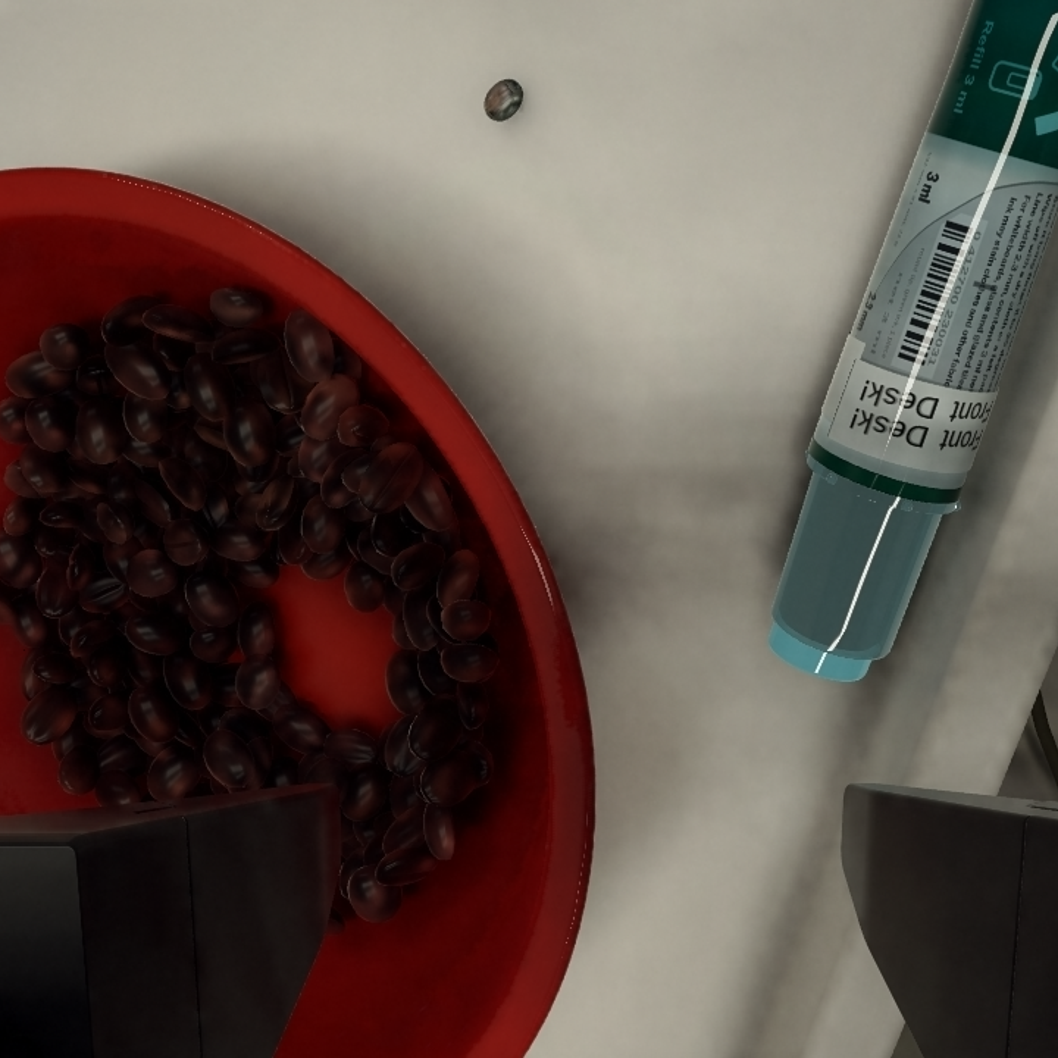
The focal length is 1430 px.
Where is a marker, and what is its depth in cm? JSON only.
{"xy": [925, 344], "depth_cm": 19.2}
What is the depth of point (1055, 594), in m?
0.190
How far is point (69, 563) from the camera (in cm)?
25.7
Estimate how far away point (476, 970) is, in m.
0.226
